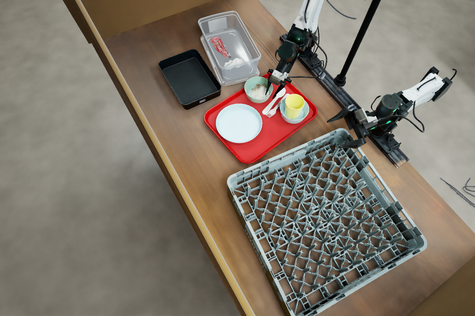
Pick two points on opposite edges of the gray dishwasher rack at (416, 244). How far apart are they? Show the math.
Actual span ≈ 50.4 cm
Opposite edges: (292, 148), (360, 288)
Apparent span = √((360 − 292)² + (288 − 148)²) = 156 px
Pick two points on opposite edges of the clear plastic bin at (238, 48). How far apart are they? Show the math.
Actual span ≈ 19.0 cm
Opposite edges: (210, 53), (249, 35)
Apparent span = √((249 − 210)² + (53 − 35)²) = 43 px
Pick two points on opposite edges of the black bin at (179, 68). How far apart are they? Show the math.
Actual span ≈ 18.5 cm
Opposite edges: (172, 89), (208, 67)
Apparent span = √((208 − 172)² + (89 − 67)²) = 42 px
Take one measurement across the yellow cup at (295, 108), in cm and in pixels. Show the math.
Actual span ≈ 9.9 cm
Opposite edges: (295, 93), (295, 118)
Apparent span = 118 − 93 = 25 px
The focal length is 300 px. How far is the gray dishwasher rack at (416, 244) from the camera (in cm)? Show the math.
Depth = focal length × actual span ÷ apparent span = 300 × 50.4 ÷ 156 = 96.9 cm
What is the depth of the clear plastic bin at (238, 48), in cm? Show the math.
Depth = focal length × actual span ÷ apparent span = 300 × 19.0 ÷ 43 = 132.6 cm
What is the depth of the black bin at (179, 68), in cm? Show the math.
Depth = focal length × actual span ÷ apparent span = 300 × 18.5 ÷ 42 = 132.1 cm
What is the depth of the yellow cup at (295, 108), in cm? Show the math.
Depth = focal length × actual span ÷ apparent span = 300 × 9.9 ÷ 25 = 118.8 cm
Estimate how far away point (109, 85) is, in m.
2.224
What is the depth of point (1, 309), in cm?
155.8
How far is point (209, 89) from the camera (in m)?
1.299
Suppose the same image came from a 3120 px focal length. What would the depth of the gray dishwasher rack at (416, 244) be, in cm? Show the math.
Depth = focal length × actual span ÷ apparent span = 3120 × 50.4 ÷ 156 = 1008.0 cm
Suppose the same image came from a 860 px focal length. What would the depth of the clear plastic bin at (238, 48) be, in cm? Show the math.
Depth = focal length × actual span ÷ apparent span = 860 × 19.0 ÷ 43 = 380.0 cm
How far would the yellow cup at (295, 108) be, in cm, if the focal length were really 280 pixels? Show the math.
Depth = focal length × actual span ÷ apparent span = 280 × 9.9 ÷ 25 = 110.9 cm
